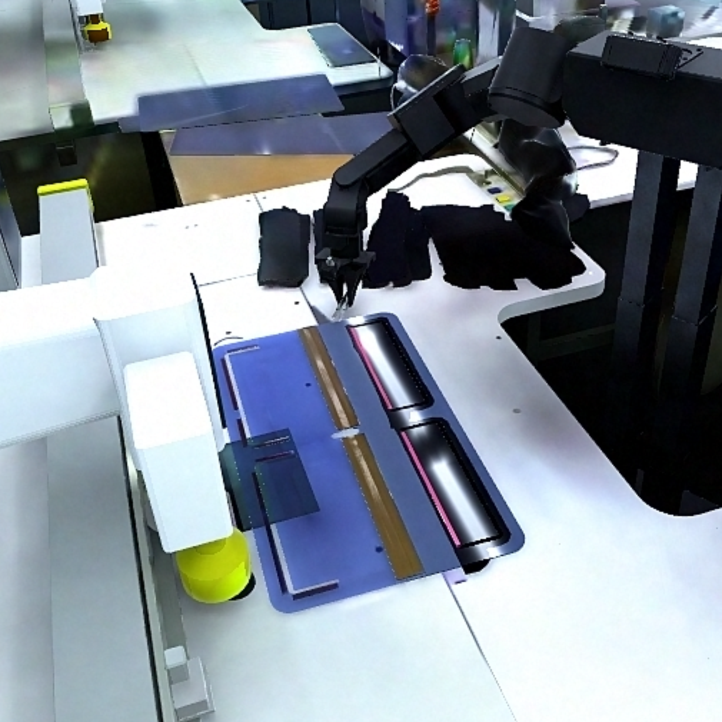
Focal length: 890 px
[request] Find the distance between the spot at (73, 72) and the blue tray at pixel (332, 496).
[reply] Roughly 2.05m.
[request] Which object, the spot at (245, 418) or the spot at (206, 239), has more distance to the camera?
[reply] The spot at (206, 239).
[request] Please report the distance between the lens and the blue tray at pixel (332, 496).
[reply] Roughly 1.31m.
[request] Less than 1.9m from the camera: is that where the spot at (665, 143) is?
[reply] Yes.
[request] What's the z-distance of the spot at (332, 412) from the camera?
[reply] Roughly 1.46m.
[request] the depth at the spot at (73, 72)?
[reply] Roughly 2.80m.
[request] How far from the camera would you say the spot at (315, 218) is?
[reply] Roughly 2.01m.
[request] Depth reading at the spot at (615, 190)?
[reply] Roughly 2.06m.
